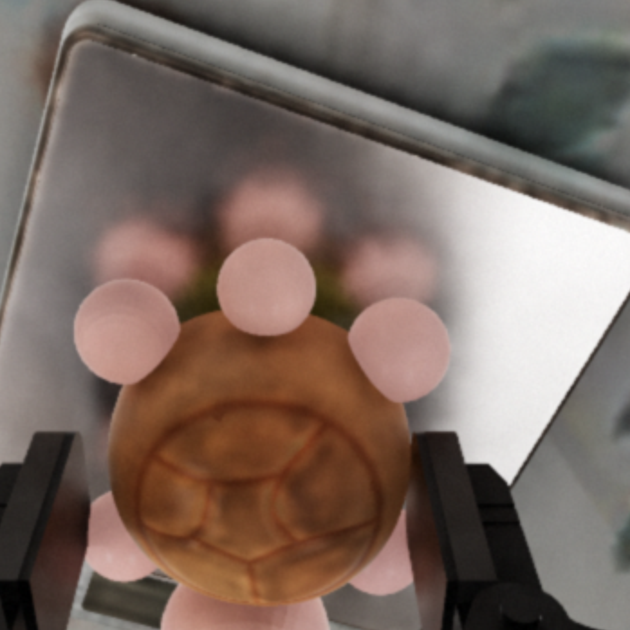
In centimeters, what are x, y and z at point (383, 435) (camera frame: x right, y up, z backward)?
(1.0, -1.8, -14.8)

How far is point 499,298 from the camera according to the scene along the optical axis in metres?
0.165

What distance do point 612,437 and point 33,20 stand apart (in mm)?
134

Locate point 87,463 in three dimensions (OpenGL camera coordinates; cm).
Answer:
(-4.2, -2.7, -17.9)

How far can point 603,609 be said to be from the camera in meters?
0.224

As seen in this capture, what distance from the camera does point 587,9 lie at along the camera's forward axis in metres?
0.160

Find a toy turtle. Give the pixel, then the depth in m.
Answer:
[233,488], 0.142 m

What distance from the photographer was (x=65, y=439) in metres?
0.154

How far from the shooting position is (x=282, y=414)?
14.1cm

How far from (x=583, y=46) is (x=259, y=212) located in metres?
0.059

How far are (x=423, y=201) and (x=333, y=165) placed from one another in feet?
0.051

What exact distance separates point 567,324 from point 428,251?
0.028m

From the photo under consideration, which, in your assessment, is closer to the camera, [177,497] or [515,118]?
[177,497]

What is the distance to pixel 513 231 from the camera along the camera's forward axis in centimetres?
16.0

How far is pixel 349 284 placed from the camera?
6.42 inches

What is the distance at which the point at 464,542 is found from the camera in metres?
0.134
